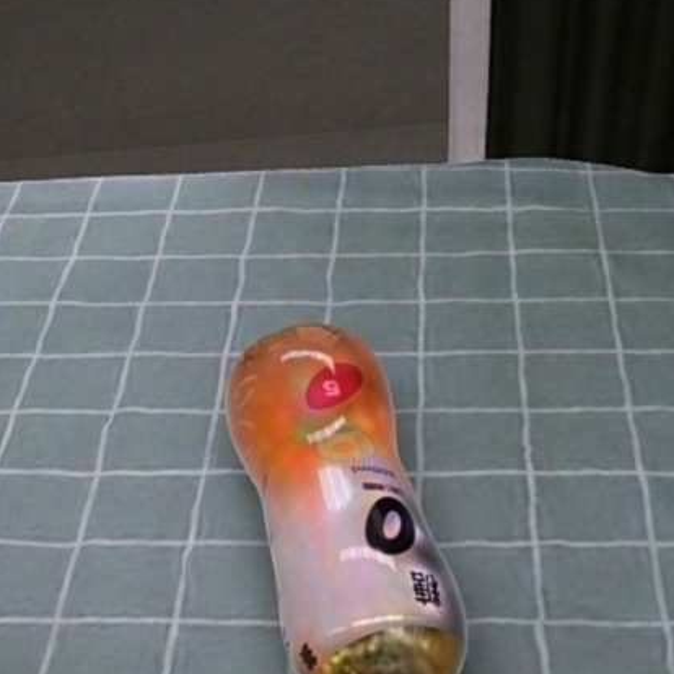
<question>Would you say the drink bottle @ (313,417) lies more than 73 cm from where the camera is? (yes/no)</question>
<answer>no</answer>
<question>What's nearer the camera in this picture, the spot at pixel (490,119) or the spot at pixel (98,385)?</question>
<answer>the spot at pixel (98,385)</answer>
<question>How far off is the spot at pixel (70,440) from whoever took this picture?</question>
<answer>54.8 cm</answer>
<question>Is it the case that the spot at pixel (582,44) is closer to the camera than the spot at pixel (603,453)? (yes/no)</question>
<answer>no</answer>
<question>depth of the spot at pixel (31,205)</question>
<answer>69.0 cm</answer>
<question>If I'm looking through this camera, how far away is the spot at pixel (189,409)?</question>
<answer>55.8 cm</answer>
